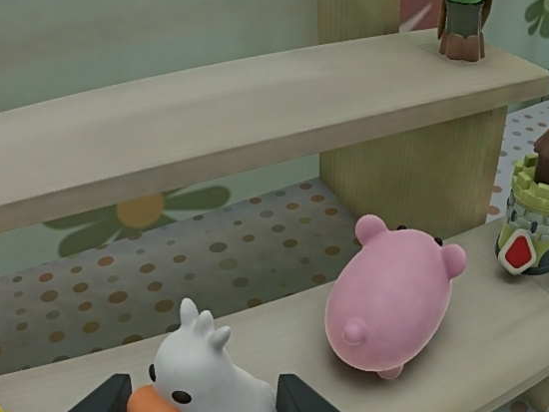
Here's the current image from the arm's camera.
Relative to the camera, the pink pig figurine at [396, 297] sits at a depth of 12.7 centimeters.
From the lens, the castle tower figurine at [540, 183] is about 16.3 centimeters away.
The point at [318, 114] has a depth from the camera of 15.0 centimeters.
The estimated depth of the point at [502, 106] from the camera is 17.1 centimeters.
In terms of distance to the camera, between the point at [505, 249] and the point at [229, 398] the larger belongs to the point at [505, 249].
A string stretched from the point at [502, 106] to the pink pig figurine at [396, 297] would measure 8.8 centimeters.
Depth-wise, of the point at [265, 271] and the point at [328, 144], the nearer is the point at [328, 144].
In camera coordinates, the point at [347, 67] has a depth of 18.2 centimeters.
